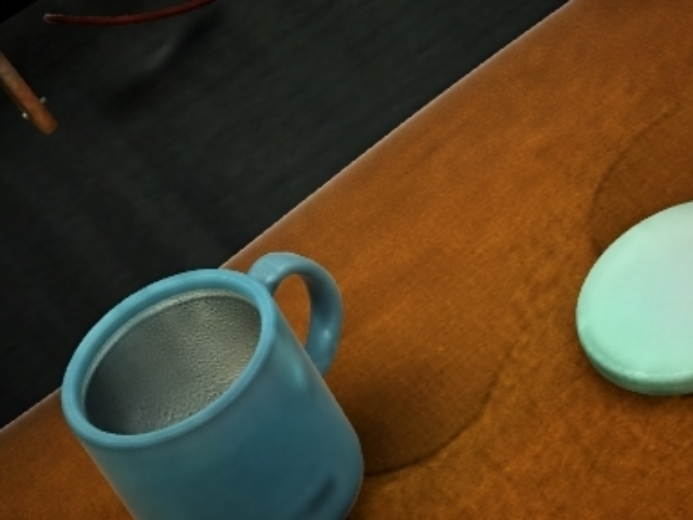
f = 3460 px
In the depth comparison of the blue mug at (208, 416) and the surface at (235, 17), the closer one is the blue mug at (208, 416).
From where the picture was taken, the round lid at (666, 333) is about 1.21 m away.
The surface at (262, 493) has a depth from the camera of 1.19 m.
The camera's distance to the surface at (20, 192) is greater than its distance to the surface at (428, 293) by 0.97 m.
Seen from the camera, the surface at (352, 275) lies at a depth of 1.33 m.
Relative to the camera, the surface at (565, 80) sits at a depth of 1.36 m.
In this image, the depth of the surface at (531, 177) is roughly 1.31 m.
